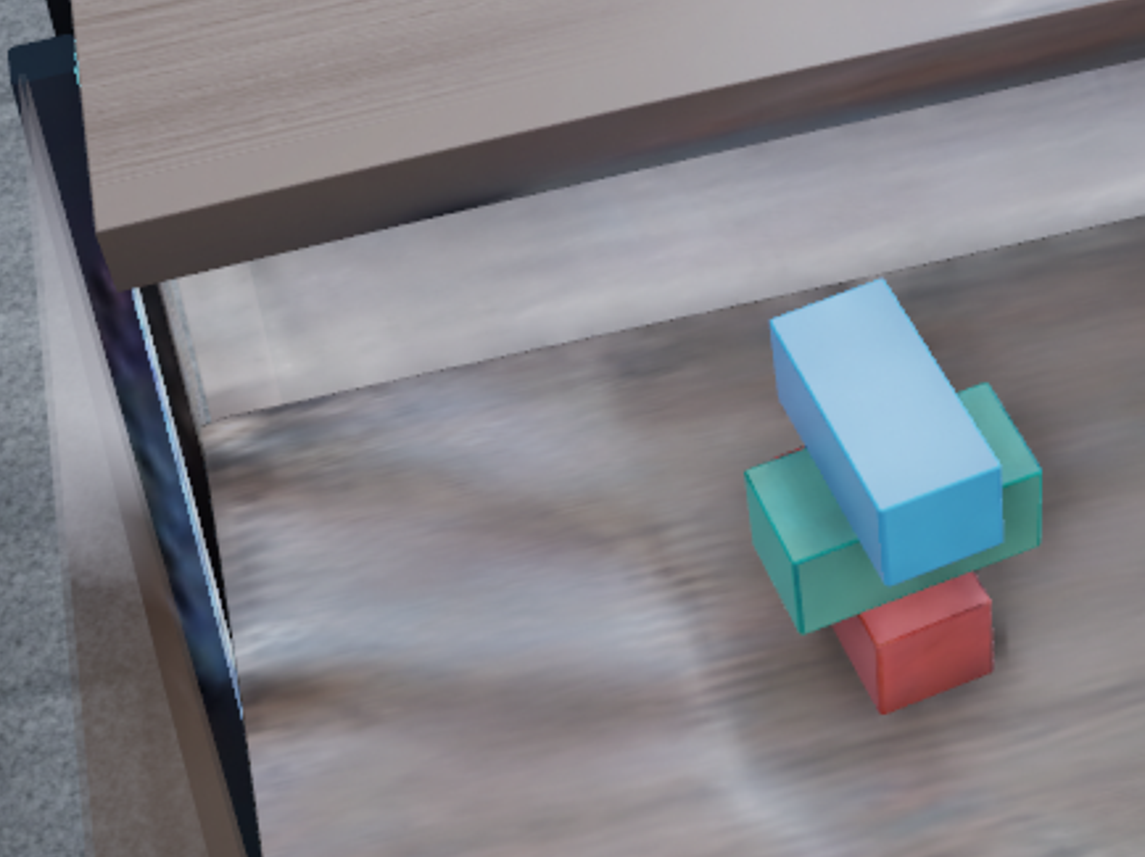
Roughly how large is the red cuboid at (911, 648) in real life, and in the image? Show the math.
Physical size ≈ 3.5 cm
Edge pixels: (857, 669), (991, 618)
Size in pixels = √((991 - 857)² + (669 - 618)²) = 143 px
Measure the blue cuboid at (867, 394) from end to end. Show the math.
Physical size ≈ 6.6 cm
Edge pixels: (815, 303), (961, 558)
Size in pixels = √((961 - 815)² + (558 - 303)²) = 294 px
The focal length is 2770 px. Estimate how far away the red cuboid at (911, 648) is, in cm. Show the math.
Distance = focal length · physical size / size in pixels = 2770 · 3.5 / 143 = 67.8 cm
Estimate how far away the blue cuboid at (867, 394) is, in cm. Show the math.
Distance = focal length · physical size / size in pixels = 2770 · 6.6 / 294 = 62.2 cm
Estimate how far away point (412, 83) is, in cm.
62.1
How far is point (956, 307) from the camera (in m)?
0.725
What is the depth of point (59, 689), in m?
1.582
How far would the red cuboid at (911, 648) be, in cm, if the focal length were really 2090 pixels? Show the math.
Distance = focal length · physical size / size in pixels = 2090 · 3.5 / 143 = 51.2 cm
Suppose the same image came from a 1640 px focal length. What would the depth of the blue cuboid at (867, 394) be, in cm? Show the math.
Distance = focal length · physical size / size in pixels = 1640 · 6.6 / 294 = 36.8 cm
